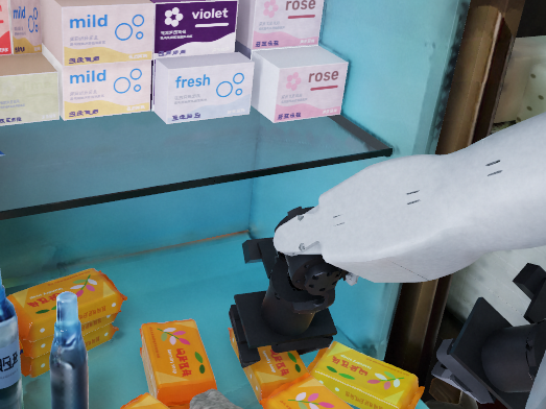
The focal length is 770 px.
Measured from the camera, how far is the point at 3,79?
2.529 feet

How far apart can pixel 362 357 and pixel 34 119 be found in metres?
0.462

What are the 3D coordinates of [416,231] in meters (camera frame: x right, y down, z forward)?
(0.119, 0.022, 0.638)

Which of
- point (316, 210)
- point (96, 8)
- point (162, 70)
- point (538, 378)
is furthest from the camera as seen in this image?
point (162, 70)

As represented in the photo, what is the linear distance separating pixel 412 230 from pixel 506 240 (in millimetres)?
75

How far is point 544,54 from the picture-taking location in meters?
0.932

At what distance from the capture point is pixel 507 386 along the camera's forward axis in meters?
0.674

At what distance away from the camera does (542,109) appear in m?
0.909

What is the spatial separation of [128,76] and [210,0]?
122 millimetres

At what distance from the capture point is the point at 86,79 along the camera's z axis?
2.661 ft

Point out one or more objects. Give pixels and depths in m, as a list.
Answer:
- glass shelf (132, 158): 0.761 m

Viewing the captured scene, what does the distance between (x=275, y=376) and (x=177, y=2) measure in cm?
42.6

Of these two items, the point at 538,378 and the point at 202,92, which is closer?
the point at 538,378

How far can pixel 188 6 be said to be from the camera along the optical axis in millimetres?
827

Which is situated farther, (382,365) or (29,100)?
(382,365)

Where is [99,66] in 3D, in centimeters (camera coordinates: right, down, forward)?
(-18.4, -14.7, 81.2)

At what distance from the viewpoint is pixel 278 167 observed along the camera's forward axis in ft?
2.548

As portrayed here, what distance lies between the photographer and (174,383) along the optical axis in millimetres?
800
